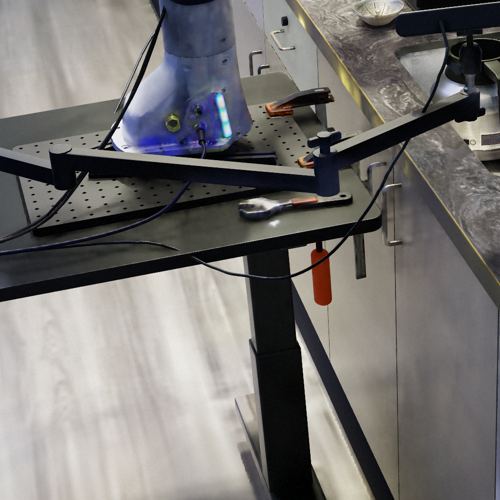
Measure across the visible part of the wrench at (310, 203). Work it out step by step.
Actual size ≈ 16.8 cm
Endpoints: (238, 209), (352, 200)
Size in pixels = √((352 − 238)² + (209 − 200)²) = 114 px
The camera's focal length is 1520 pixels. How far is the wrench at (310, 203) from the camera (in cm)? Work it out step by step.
Distance from the camera = focal length × actual size ÷ size in pixels = 1520 × 16.8 ÷ 114 = 224.0 cm
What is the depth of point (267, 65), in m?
3.203
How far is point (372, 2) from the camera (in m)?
2.659
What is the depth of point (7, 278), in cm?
213.6
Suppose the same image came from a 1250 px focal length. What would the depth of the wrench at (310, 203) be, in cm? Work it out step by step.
Distance from the camera = focal length × actual size ÷ size in pixels = 1250 × 16.8 ÷ 114 = 184.2 cm
